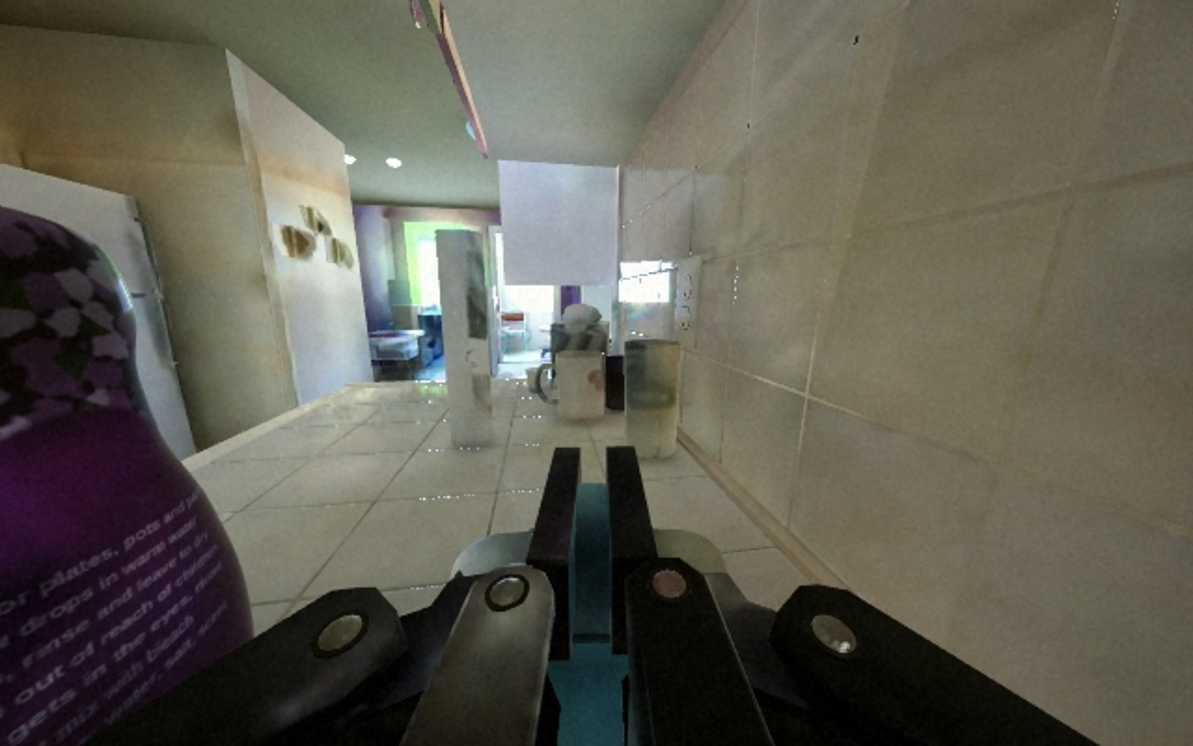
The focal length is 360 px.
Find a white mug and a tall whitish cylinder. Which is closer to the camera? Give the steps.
White mug: at (575, 394), depth ~ 54.5 cm
Tall whitish cylinder: at (466, 271), depth ~ 41.7 cm
Depths: 41.7 < 54.5
Closer: tall whitish cylinder
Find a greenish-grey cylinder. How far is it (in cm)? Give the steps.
Location: (658, 407)
Opposite edges: (653, 339), (653, 458)
Apparent size = 458 - 339 = 119 px
Actual size ~ 15.0 cm
Depth = focal length * actual size / apparent size = 360 * 15.0 / 119 = 45.4 cm
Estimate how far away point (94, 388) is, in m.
0.095
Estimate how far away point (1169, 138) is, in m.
0.111
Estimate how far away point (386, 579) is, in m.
0.247
